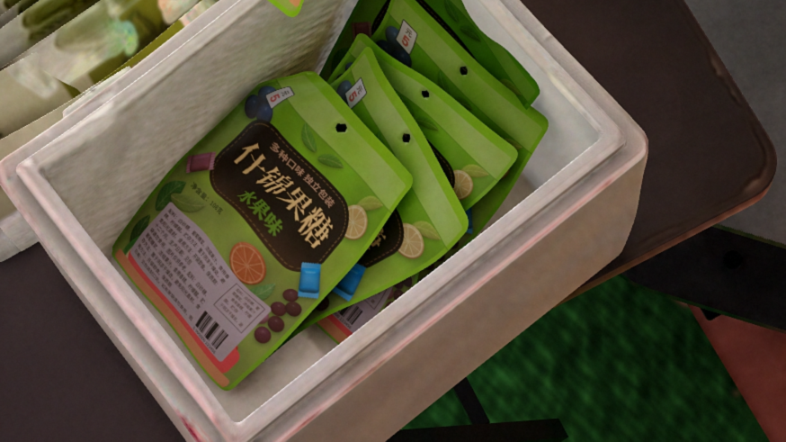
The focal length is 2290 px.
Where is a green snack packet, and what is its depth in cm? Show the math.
Pixel: (242, 266)
Endpoints: (188, 150), (329, 292)
Size in pixels = sqrt((329 - 188)^2 + (292 - 150)^2) = 200 px
Physical size ≈ 11.7 cm
Distance from the camera = focal length * physical size / size in pixels = 2290 * 11.7 / 200 = 134.0 cm
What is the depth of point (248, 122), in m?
1.29
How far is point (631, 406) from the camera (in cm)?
205.7
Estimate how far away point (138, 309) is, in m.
1.16
